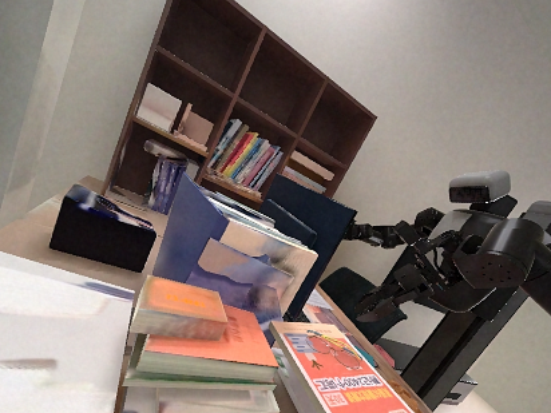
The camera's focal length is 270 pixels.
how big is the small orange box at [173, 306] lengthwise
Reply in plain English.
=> Estimated 12.4 cm.
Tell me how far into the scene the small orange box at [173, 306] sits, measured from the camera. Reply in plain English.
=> Roughly 34.8 cm from the viewpoint.
